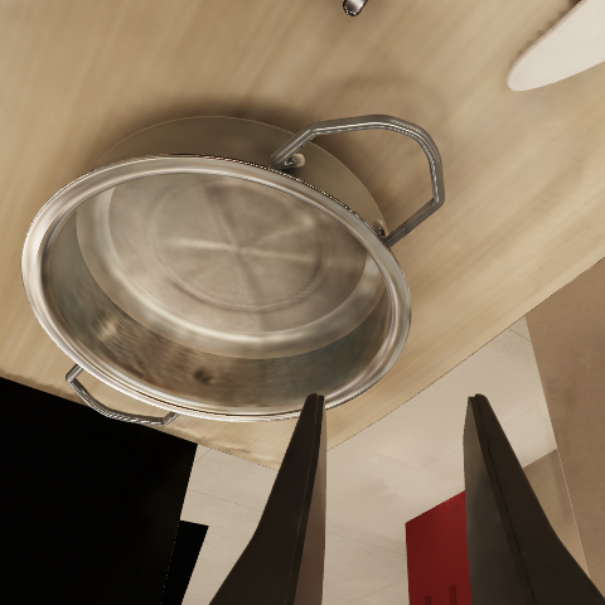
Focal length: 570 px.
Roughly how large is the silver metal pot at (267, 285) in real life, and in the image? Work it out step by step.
Real size ≈ 9.4 cm
Edge pixels: (21, 272), (402, 269)
Size in pixels = √((402 − 21)² + (272 − 269)²) = 381 px
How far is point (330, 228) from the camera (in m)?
0.169
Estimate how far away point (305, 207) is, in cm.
16.3
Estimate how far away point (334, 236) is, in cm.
17.1
